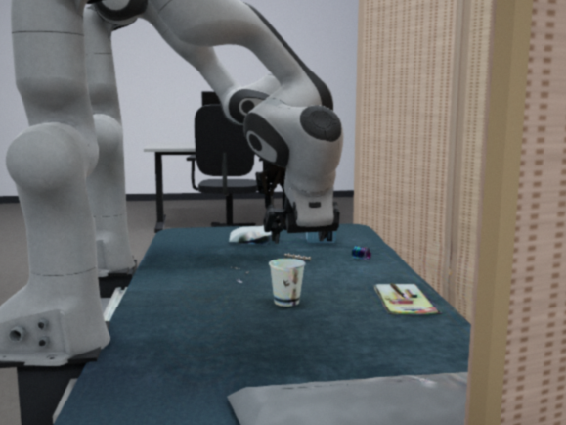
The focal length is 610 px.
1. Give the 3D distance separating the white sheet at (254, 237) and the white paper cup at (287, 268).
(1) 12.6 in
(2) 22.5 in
(2) 22.5 in
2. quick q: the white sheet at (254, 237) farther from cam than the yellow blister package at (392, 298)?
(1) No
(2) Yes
(2) Yes
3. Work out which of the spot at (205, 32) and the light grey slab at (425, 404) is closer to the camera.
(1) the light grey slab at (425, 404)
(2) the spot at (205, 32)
(1) the light grey slab at (425, 404)
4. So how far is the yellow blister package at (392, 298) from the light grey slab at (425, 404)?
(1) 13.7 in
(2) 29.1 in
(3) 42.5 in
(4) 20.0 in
(4) 20.0 in
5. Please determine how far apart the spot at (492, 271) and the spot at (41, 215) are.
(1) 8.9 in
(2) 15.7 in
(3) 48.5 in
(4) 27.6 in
(4) 27.6 in
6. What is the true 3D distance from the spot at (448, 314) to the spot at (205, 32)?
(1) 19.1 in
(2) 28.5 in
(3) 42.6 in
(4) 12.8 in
(2) 28.5 in
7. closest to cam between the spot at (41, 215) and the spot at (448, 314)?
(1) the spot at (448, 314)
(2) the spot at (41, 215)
(2) the spot at (41, 215)
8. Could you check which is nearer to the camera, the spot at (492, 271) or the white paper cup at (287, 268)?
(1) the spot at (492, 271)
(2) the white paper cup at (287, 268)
(1) the spot at (492, 271)
